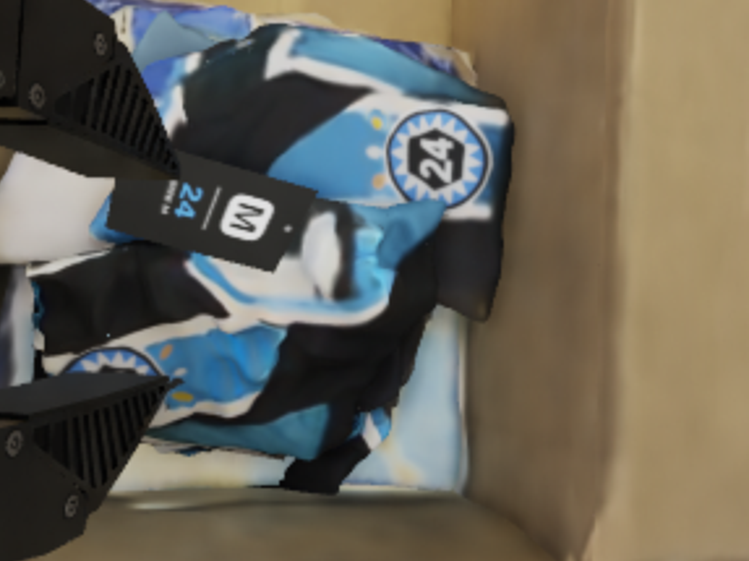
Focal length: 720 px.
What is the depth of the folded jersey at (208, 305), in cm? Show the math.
True size ≈ 21.1 cm
Edge pixels: (24, 270), (398, 342)
Size in pixels = √((398 − 24)² + (342 − 270)²) = 381 px
Depth = focal length × true size / size in pixels = 720 × 21.1 / 381 = 39.9 cm
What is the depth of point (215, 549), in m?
0.302
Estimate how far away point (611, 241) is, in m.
0.320
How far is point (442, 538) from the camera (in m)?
0.358
